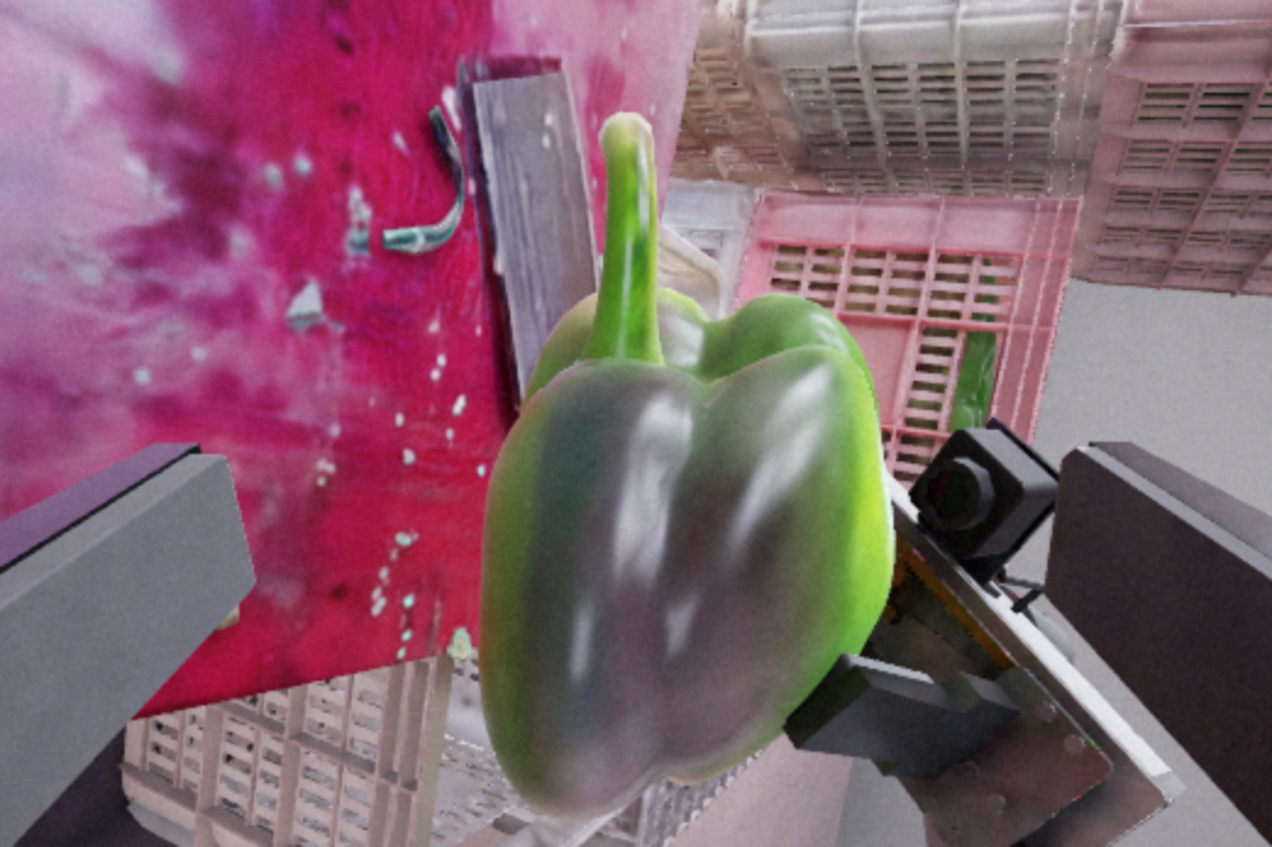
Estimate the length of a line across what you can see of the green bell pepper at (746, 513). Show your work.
Actual size ~ 6.0 cm
Edge pixels: (505, 437), (893, 560)
Apparent size = sqrt((893 - 505)**2 + (560 - 437)**2) = 407 px
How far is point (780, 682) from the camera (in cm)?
10.2
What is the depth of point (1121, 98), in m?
0.618
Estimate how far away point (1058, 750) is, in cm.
16.3
